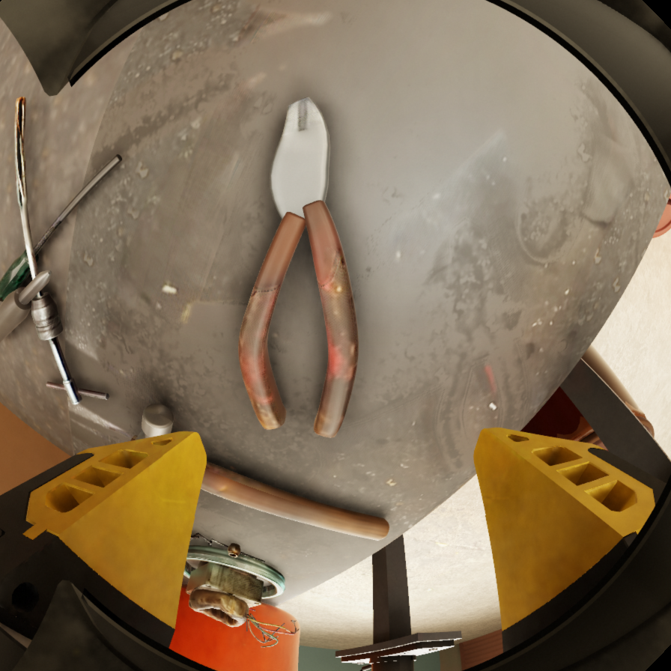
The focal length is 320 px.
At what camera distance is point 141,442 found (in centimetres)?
7.8

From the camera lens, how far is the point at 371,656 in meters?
0.295

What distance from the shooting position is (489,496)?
82 millimetres

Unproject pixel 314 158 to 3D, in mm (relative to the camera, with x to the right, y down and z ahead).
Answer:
(-8, -75, 121)

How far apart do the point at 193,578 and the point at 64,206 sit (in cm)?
43.3

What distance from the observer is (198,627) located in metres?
0.321

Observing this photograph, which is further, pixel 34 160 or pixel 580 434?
pixel 580 434

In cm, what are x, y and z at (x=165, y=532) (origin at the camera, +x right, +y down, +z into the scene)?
(-4.6, 5.4, 6.7)

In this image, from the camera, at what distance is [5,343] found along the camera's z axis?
0.190 meters

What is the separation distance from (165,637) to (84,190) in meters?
0.211

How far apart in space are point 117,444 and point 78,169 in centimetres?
17.0

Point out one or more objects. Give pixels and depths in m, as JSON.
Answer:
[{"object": "copper wound stator coil", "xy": [230, 587], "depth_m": 0.287}, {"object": "green handled screwdriver", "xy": [85, 192], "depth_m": 0.132}, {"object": "red handled pliers", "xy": [303, 186], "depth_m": 0.127}, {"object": "wooden handled hammer", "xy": [347, 522], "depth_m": 0.234}]

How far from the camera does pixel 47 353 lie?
0.192 m

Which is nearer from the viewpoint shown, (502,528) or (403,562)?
(502,528)

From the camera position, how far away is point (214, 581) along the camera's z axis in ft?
0.919

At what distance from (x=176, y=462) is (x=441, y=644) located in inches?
17.54

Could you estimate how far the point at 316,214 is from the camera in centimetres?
13.1

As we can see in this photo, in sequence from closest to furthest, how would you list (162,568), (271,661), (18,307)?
(162,568) < (18,307) < (271,661)
